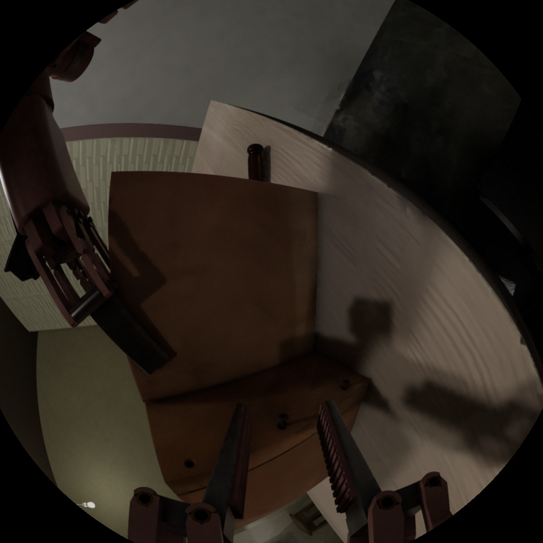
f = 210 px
Tell me the distance from the viewpoint to the screwdriver at pixel (x=254, y=159). Answer: 0.244 metres.
Range to the surface at (x=325, y=498)? Answer: 0.200 metres.
What distance separates the surface at (x=341, y=102) from the camera? Answer: 1.240 metres.
